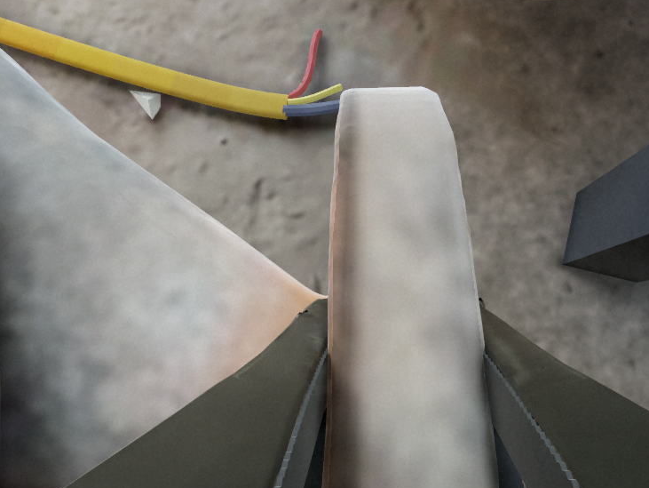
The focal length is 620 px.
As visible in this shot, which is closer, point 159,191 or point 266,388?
point 266,388

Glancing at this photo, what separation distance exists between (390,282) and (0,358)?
8.6 centimetres

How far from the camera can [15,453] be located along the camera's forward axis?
121 millimetres

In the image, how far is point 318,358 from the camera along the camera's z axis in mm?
71

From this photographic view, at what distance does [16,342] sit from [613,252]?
26.1 centimetres

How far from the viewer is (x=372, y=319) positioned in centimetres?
7.6

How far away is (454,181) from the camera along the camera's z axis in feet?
0.293

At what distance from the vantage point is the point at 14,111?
0.494ft

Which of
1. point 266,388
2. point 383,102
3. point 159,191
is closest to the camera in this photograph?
point 266,388

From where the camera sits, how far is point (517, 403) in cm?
5.9

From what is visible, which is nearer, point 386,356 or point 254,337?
point 386,356

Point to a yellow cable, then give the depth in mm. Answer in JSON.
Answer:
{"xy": [33, 37], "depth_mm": 388}

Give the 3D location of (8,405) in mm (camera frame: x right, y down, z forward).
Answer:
(-60, 31, 123)

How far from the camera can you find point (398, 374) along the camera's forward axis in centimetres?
7.2

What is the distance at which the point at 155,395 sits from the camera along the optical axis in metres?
0.121

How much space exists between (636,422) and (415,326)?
0.093 ft

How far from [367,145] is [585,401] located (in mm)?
53

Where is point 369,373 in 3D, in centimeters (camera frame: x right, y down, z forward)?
(0.5, 1.5, 7.2)
